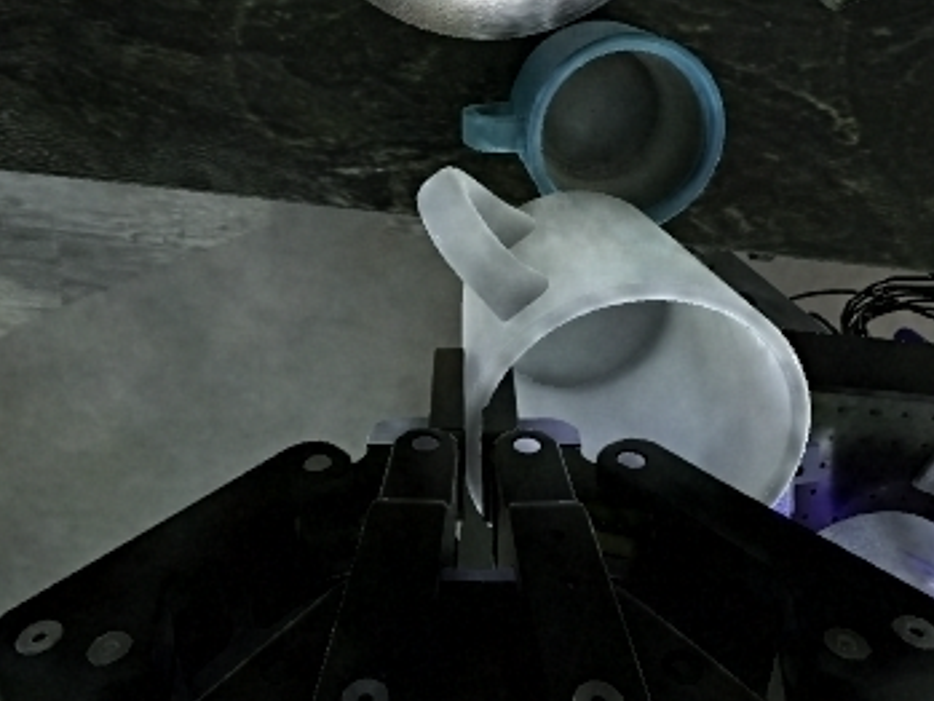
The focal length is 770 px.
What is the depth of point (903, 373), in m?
0.60
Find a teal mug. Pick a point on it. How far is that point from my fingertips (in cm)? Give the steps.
Where the fingertips would meet: at (472, 390), depth ≈ 18.4 cm
Teal mug: at (667, 121), depth ≈ 37.3 cm
Ahead = object depth - fingertip depth = 37.3 - 18.4 = 18.9 cm
Right of the fingertips ≈ 9.6 cm
Down from the fingertips ≈ -11.1 cm
Straight-line distance = √(ahead² + right² + down²) = √(18.9² + 9.6² + (-11.1)²) = 23.9 cm
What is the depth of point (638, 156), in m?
0.39
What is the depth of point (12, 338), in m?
1.38
